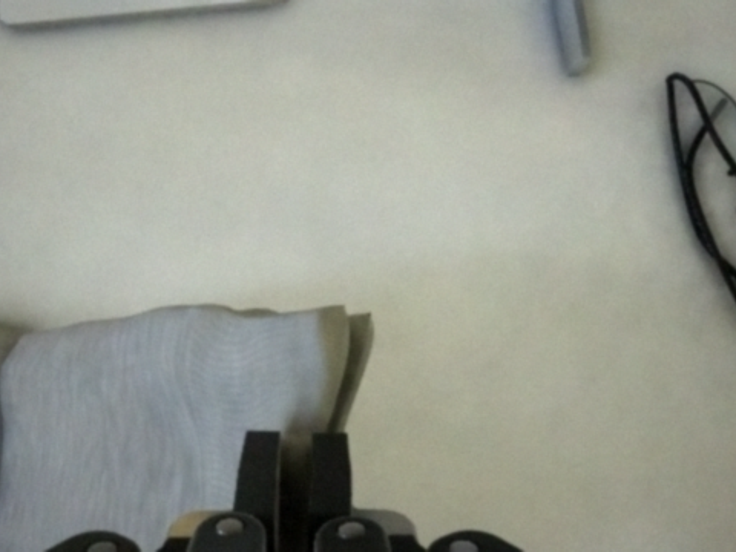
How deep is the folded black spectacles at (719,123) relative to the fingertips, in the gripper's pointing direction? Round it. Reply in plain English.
That'd be 29 cm.
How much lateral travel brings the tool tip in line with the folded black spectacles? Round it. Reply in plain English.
22 cm right, roughly.
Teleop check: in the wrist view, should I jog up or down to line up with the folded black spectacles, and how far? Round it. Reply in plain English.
It's 6 cm up.
